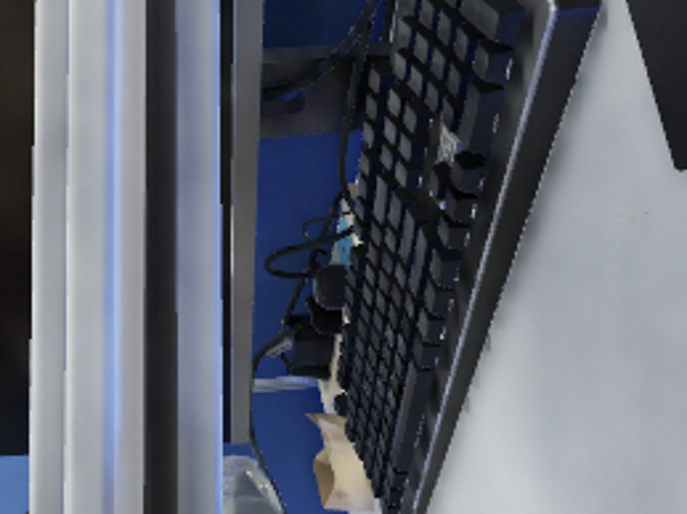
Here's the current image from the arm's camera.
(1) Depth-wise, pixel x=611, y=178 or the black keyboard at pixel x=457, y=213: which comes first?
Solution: Pixel x=611, y=178
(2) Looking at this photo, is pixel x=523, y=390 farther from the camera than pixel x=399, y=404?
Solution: No
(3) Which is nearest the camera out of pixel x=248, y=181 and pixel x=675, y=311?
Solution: Pixel x=675, y=311
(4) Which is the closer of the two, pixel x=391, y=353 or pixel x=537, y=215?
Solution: Pixel x=537, y=215
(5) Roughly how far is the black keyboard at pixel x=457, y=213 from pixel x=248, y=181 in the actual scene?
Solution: 13.4 centimeters
